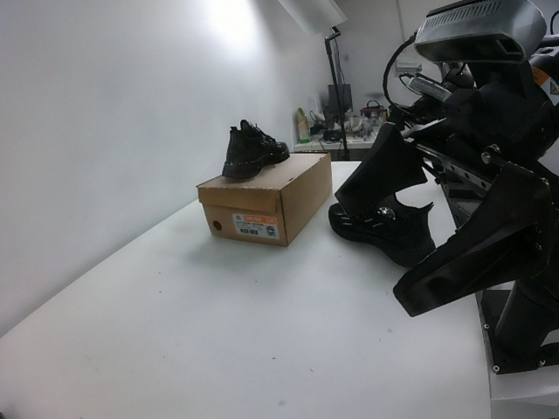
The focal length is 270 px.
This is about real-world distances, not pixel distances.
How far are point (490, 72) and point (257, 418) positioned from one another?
35.3 centimetres

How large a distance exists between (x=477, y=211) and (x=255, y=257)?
467 mm

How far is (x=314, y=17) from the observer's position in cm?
102.1

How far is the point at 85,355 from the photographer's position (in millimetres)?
302

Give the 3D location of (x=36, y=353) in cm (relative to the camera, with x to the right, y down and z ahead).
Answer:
(-42.8, 25.3, 28.9)

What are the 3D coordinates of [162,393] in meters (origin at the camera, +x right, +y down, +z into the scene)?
(-0.143, 0.224, 0.254)

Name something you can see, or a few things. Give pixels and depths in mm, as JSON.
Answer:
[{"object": "brown cardboard shoe box", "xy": [308, 177], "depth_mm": 605}]

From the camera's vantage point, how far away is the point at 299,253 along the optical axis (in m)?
0.516

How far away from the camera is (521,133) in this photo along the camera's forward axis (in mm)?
96

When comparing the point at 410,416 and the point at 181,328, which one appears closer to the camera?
the point at 410,416

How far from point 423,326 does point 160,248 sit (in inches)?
22.66

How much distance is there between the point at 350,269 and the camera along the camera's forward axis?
445 millimetres

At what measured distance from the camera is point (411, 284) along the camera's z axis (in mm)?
94

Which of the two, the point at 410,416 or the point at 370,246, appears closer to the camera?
the point at 410,416

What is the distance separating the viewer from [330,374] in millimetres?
265

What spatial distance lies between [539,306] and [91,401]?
52.5 centimetres

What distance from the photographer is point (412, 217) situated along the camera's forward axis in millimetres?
392

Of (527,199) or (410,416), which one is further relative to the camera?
(410,416)
